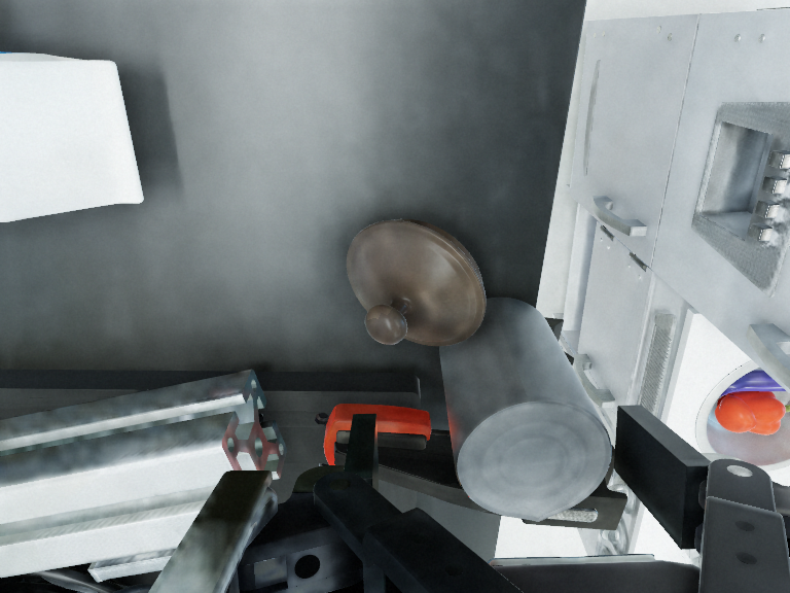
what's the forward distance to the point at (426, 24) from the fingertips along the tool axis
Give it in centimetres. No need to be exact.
Depth-wise, along the approach, the point at (426, 24) lies in front of the fingers by 1 centimetre.
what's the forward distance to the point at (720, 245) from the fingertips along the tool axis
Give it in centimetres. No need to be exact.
Depth-wise, along the approach, the point at (720, 245) lies in front of the fingers by 30 centimetres.
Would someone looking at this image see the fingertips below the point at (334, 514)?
No.
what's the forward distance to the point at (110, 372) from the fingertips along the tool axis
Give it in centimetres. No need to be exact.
Depth-wise, along the approach, the point at (110, 372) lies in front of the fingers by 4 centimetres.
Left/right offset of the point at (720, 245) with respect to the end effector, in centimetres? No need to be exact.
The lateral move that lines the hand up with the point at (720, 245) is 26 centimetres right.
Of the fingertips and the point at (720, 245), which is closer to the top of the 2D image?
The point at (720, 245) is nearer the top of the 2D image than the fingertips.
